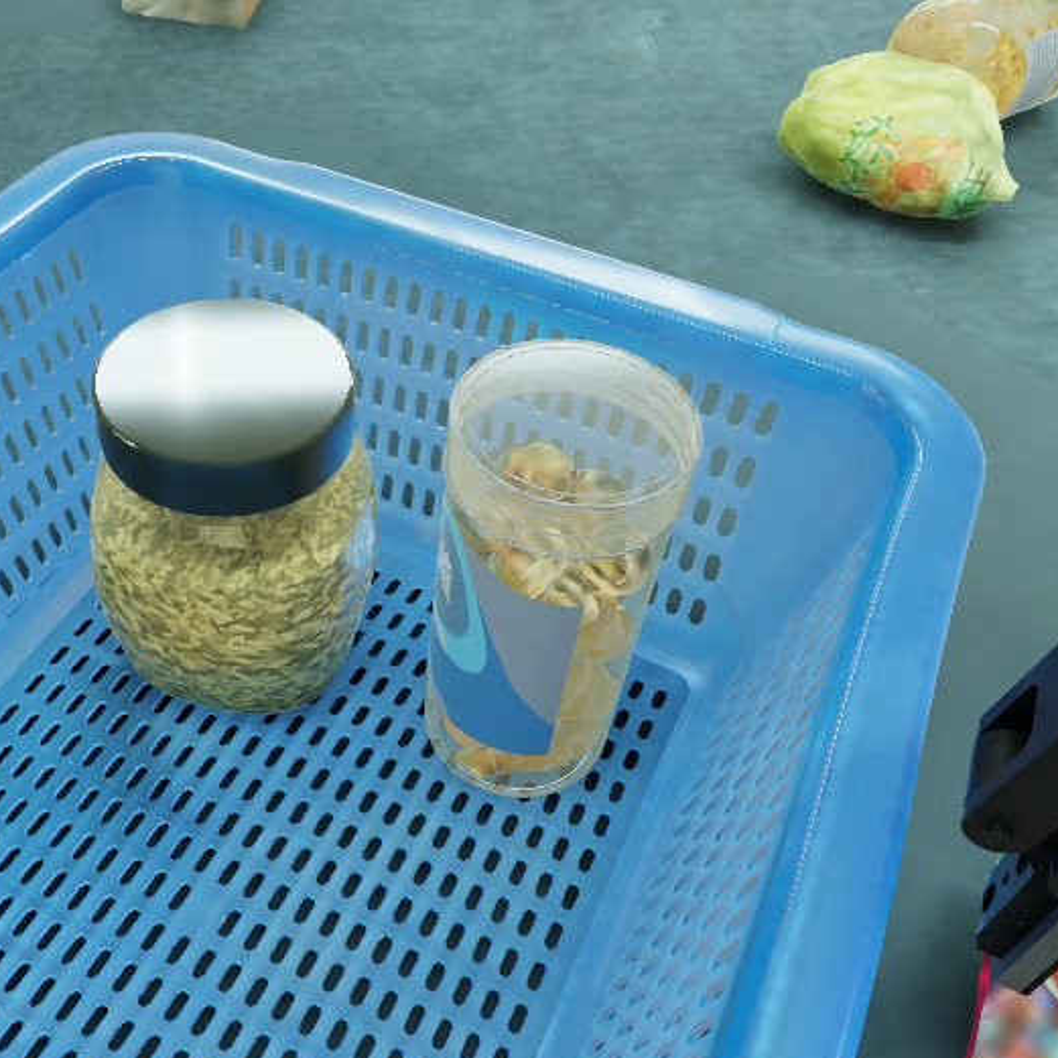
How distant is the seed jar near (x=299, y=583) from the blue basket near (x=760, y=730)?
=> 12.0 centimetres
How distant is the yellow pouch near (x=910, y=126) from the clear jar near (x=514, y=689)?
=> 37.1 centimetres
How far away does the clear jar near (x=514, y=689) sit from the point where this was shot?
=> 28.9 centimetres
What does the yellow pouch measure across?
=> 9.3 centimetres
